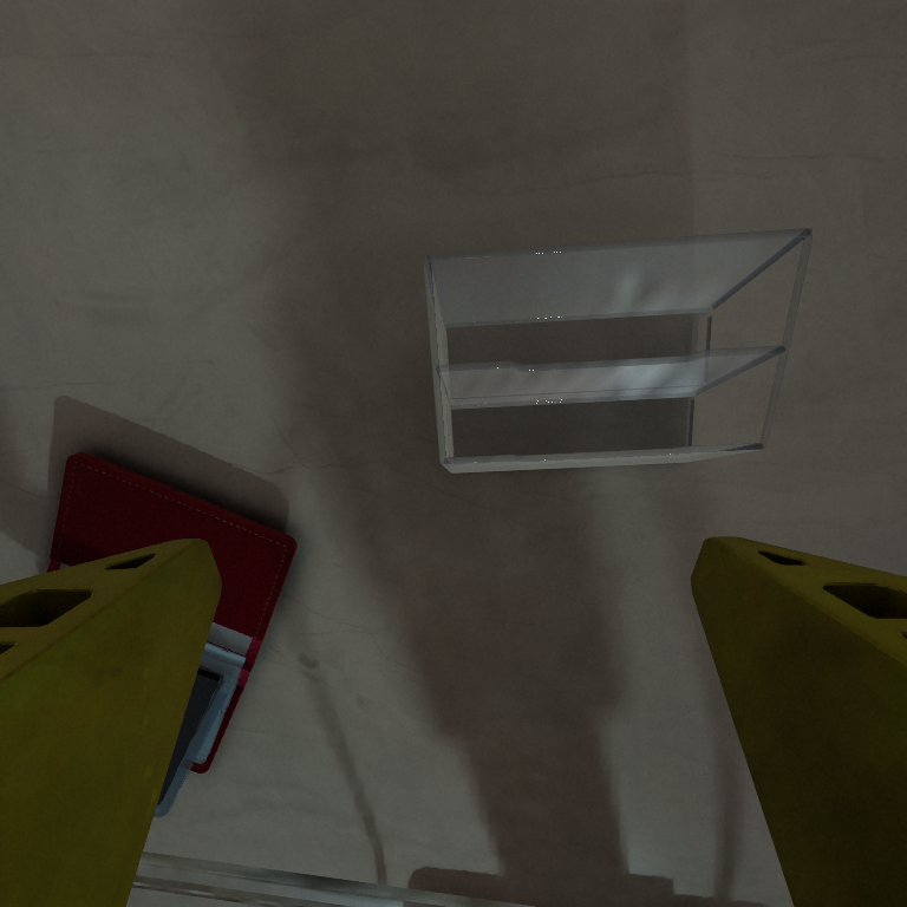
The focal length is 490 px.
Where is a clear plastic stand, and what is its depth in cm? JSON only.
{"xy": [535, 390], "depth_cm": 17.4}
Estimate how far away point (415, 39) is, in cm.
17.6
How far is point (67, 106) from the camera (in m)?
0.185
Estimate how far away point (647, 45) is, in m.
0.174
